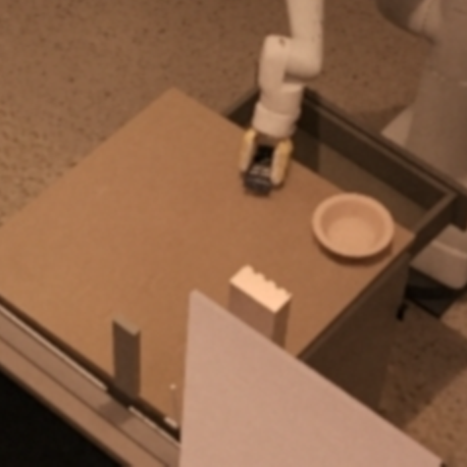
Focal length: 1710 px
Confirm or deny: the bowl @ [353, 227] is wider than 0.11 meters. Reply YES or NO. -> YES.
